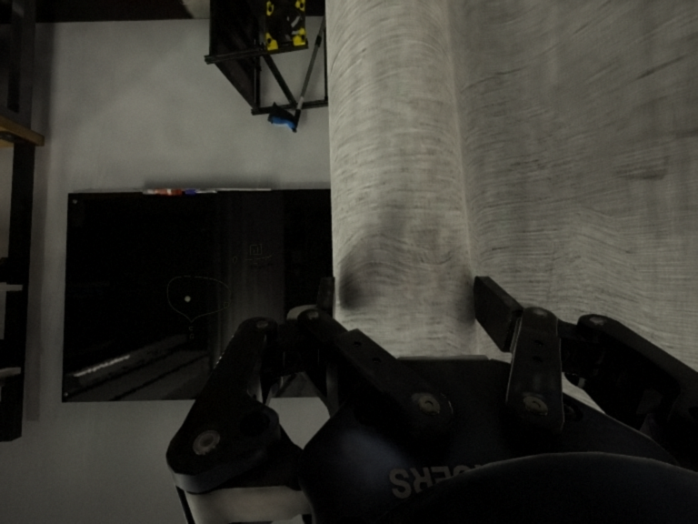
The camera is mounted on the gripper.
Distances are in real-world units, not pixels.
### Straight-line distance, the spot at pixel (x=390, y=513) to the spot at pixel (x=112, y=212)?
approx. 167 centimetres

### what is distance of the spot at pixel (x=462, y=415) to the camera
approx. 8 centimetres

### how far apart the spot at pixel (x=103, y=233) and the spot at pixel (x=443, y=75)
approx. 162 centimetres

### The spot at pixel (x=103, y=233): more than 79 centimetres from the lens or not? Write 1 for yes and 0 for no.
1

